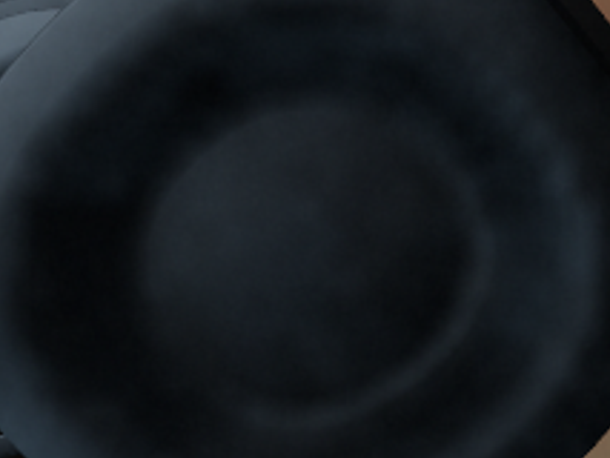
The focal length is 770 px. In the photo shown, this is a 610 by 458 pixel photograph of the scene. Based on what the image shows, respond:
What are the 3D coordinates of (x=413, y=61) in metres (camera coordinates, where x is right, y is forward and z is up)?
(0.009, 0.064, 0.014)

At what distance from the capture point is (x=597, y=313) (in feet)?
0.229

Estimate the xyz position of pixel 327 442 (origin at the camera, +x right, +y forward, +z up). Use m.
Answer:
(0.002, 0.080, -0.022)

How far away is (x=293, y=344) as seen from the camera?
78 millimetres

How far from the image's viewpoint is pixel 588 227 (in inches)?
2.66

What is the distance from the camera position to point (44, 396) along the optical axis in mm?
71

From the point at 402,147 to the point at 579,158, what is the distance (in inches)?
0.60

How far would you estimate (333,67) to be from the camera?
2.62 inches

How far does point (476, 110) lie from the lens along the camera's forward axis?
6.6cm

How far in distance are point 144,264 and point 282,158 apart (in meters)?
0.017

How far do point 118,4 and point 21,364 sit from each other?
34mm

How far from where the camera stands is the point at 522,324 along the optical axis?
0.074m

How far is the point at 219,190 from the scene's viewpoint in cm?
7.2
